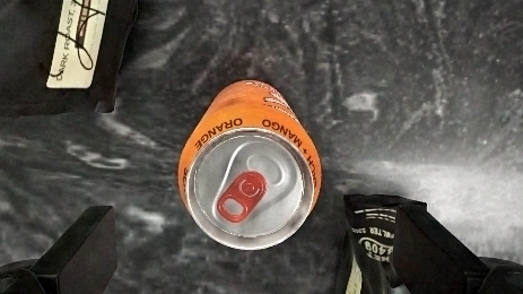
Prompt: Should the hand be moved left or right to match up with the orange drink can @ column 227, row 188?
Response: left

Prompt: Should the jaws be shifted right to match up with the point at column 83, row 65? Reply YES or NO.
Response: NO

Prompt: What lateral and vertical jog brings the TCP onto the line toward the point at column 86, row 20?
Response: 0.100 meters to the left; 0.072 meters up

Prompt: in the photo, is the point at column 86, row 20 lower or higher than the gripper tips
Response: higher

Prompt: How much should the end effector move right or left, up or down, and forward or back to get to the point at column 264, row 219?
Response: 0.005 meters to the right; 0.018 meters down; 0.032 meters forward

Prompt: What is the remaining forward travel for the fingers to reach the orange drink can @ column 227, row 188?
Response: 0.033 meters

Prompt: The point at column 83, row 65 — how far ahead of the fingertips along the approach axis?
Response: 0.121 meters

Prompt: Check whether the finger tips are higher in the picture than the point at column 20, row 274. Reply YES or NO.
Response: YES

